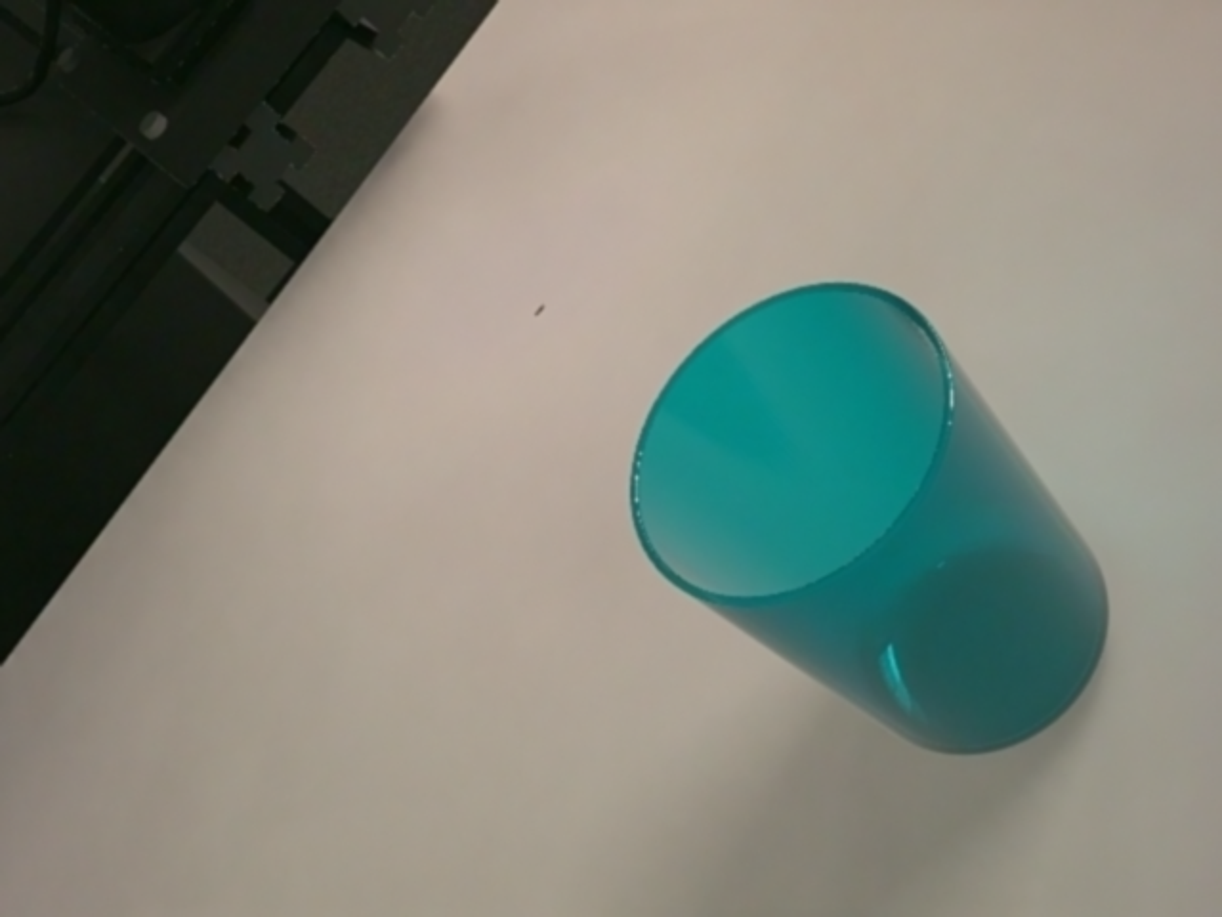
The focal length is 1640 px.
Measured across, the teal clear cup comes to 0.065 m.
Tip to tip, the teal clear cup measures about 0.111 m.
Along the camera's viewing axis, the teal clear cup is 0.290 m out.
